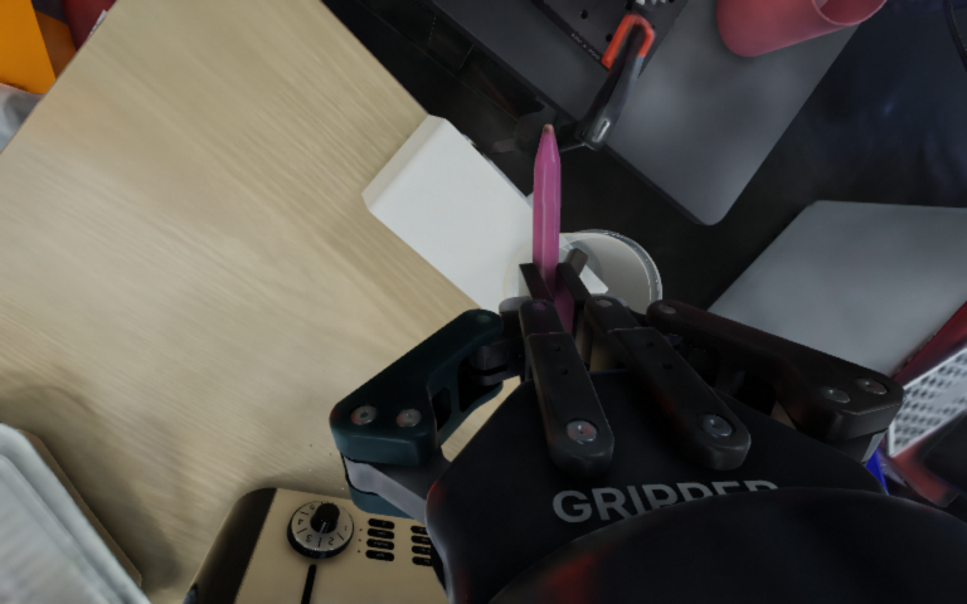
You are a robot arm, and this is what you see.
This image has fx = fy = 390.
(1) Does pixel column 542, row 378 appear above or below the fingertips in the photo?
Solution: Below.
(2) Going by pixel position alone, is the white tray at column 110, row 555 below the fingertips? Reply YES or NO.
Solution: YES.
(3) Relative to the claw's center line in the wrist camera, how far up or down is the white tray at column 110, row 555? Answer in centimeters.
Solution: Down: 24.4 centimetres.
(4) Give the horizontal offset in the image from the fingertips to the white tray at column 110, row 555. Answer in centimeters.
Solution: Left: 31.5 centimetres.
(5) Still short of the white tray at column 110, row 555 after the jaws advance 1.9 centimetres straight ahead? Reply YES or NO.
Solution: YES.
